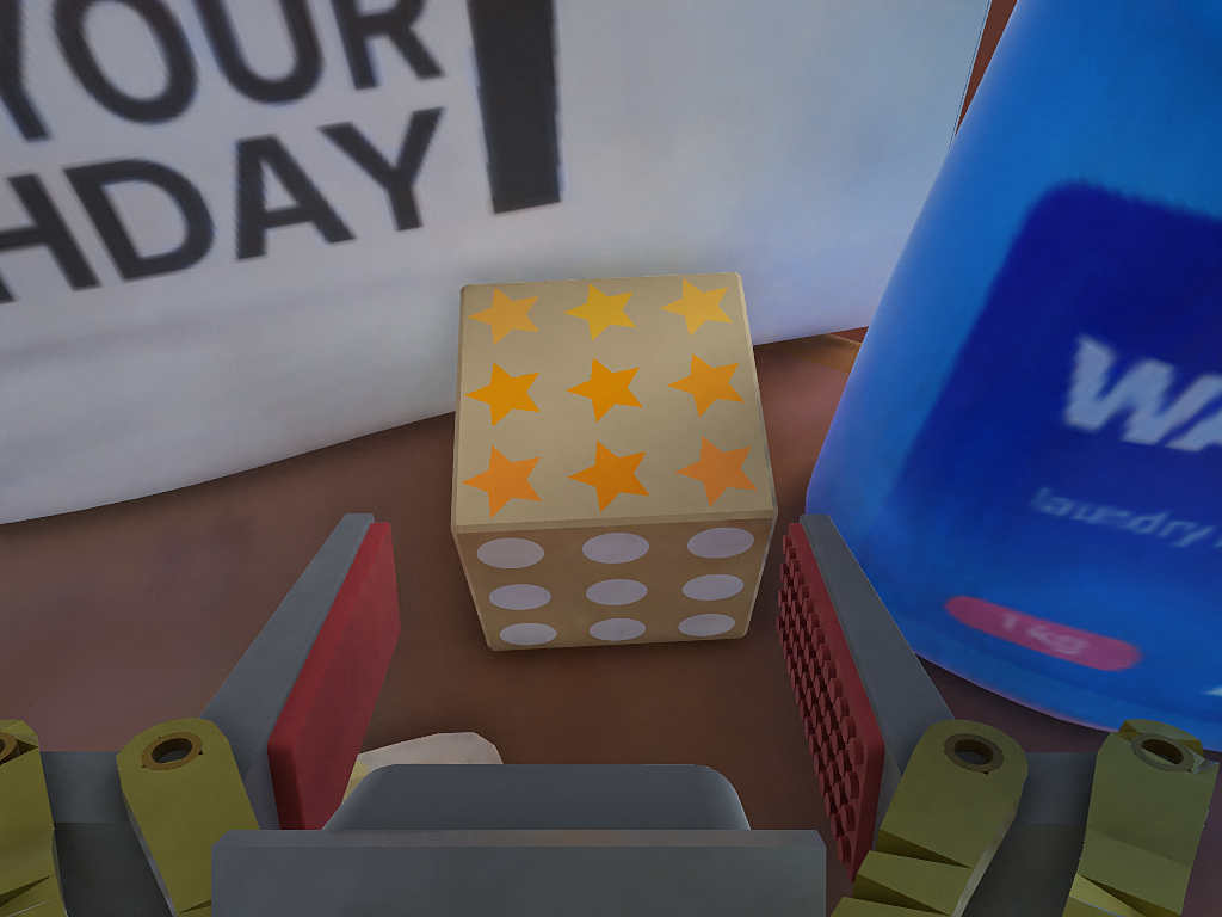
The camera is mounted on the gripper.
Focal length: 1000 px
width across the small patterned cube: 5.5 centimeters
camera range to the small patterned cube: 17.8 centimeters
